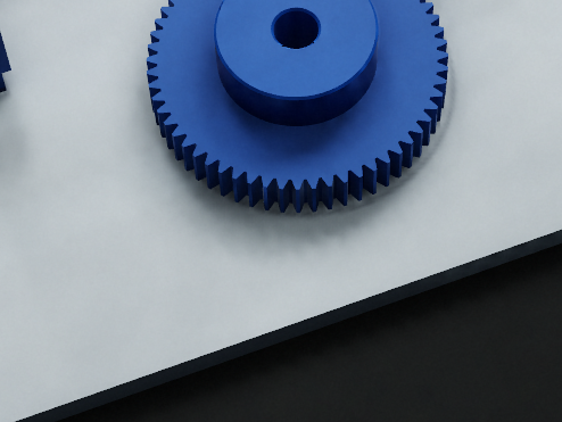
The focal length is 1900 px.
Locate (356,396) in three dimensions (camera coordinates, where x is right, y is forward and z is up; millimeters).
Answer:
(15, 375, -37)

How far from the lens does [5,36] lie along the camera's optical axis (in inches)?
16.09

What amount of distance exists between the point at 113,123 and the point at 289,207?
0.138 feet

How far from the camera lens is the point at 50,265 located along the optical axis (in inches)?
15.06

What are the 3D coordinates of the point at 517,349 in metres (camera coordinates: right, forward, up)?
(0.047, 0.379, -0.028)

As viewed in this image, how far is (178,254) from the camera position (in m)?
0.383

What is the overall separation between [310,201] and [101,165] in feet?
0.146

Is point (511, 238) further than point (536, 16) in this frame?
No

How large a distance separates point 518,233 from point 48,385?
99 mm

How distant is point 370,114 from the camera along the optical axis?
38.5cm

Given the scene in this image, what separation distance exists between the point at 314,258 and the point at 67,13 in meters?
0.080

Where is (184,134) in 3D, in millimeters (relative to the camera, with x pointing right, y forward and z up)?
(-19, 385, 15)

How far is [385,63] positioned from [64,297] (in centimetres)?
8.1

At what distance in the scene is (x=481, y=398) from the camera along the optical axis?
0.374 meters

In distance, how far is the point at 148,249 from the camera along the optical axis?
0.384m

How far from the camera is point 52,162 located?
394 mm

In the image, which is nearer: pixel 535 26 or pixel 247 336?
pixel 247 336

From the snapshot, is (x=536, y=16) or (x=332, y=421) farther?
(x=536, y=16)

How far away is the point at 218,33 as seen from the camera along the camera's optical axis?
38.3cm

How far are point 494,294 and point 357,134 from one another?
0.139 ft

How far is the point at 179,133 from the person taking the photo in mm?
385
